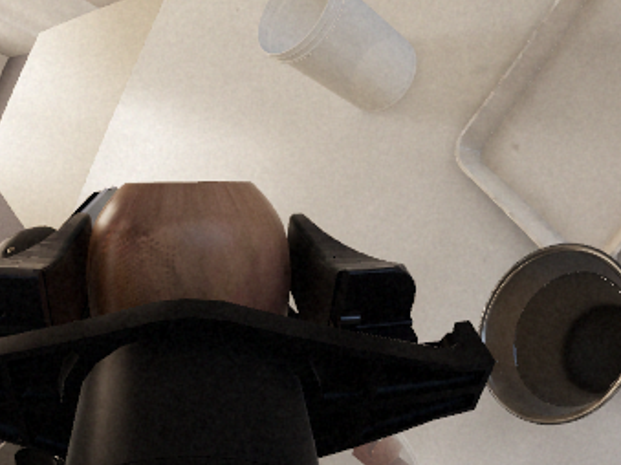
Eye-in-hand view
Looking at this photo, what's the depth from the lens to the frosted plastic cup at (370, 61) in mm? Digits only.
478
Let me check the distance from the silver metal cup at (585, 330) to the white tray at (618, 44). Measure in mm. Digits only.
240
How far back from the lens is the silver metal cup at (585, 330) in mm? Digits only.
272
